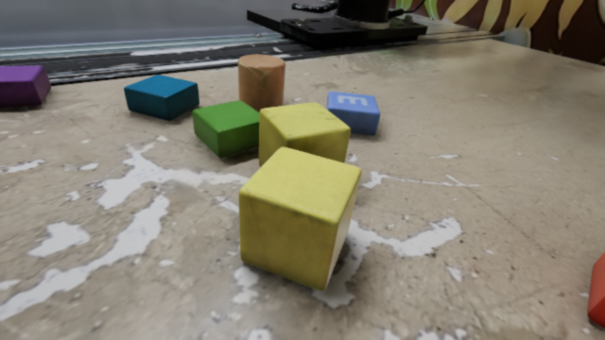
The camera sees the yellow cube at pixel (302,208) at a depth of 8.7 centimetres.
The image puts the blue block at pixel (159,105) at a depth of 18.1 centimetres.
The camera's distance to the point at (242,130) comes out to 15.7 centimetres.
